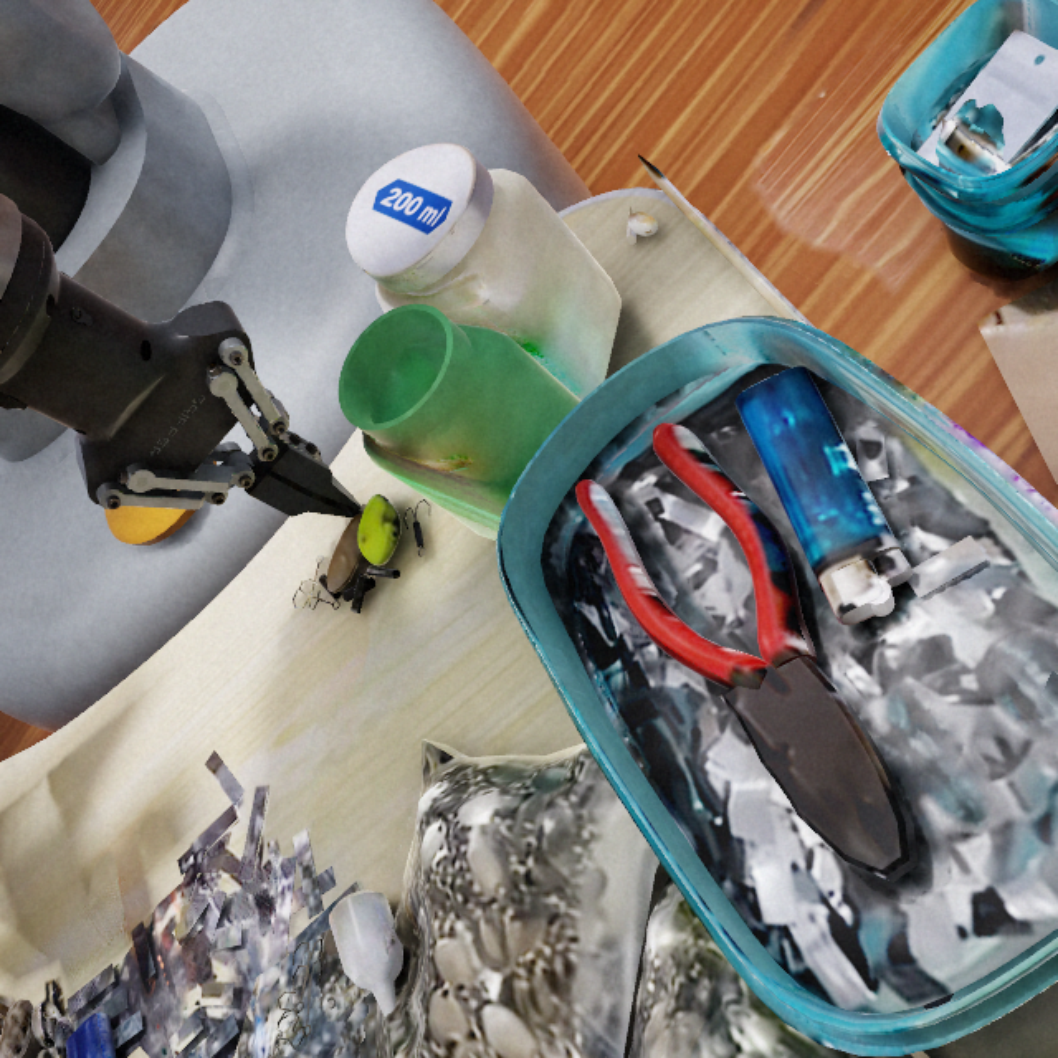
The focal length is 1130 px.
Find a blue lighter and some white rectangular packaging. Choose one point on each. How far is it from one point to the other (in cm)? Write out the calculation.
Blue lighter: at (845, 554), depth ≈ 32.0 cm
White rectangular packaging: at (1022, 101), depth ≈ 62.3 cm
Difference across the image ≈ 30.3 cm
Depth difference = 62.3 − 32.0 = 30.3 cm
Straight-line distance = √(difference across the image² + depth difference²) = √(30.3² + 30.3²) = 42.9 cm
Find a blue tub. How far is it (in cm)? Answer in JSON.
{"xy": [997, 22], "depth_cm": 64.7}
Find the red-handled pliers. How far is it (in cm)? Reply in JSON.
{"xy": [881, 842], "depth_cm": 28.4}
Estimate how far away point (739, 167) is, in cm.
85.2
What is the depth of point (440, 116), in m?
0.658
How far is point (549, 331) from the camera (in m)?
0.434
